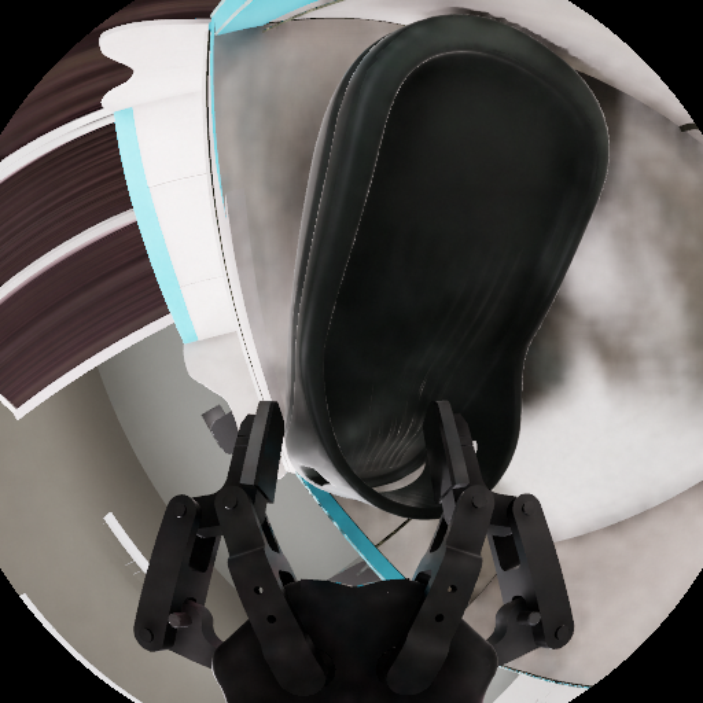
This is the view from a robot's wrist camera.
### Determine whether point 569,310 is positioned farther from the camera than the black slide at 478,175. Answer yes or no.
yes

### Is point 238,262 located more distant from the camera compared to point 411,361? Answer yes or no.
no

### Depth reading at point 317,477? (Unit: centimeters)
16.1 cm

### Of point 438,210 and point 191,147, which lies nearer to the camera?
point 438,210

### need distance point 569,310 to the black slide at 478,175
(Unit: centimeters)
6.7 cm

